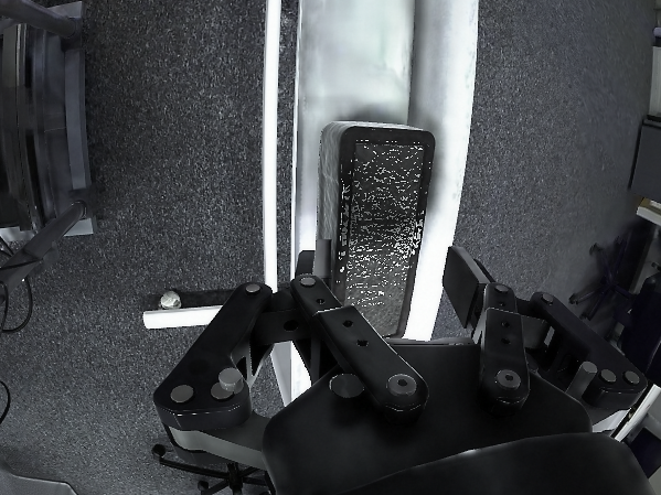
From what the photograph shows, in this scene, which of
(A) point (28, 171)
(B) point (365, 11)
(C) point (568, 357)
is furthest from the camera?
(A) point (28, 171)

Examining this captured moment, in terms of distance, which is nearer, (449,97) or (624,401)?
(624,401)

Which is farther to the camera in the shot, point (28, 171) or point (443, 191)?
point (28, 171)

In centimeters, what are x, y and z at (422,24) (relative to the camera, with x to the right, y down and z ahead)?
(5.1, -12.2, 16.0)

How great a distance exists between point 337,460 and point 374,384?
0.059 feet

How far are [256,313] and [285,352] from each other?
76.8 cm

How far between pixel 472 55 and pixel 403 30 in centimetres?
3.9

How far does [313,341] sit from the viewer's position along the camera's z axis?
100 millimetres

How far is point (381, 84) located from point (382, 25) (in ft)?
0.105

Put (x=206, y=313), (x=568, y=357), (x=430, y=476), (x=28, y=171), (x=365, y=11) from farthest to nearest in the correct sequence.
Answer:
(x=206, y=313) > (x=28, y=171) > (x=365, y=11) > (x=568, y=357) > (x=430, y=476)

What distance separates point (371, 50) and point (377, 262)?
10.9 centimetres

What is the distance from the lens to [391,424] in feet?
0.221

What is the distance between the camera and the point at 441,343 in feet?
0.311

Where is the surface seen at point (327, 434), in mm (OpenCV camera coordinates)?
(-1, 39, 65)

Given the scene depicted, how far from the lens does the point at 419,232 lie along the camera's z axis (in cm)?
17.3

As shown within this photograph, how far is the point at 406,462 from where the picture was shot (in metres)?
0.059

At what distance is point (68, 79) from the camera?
59.4 cm

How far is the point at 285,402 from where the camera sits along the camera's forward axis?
2.252ft

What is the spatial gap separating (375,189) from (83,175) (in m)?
0.843

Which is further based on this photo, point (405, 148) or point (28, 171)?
point (28, 171)

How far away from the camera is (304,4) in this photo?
139 millimetres

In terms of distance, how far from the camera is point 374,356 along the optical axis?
3.10 inches

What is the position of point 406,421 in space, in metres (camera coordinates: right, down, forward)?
(0.016, 0.036, 0.066)
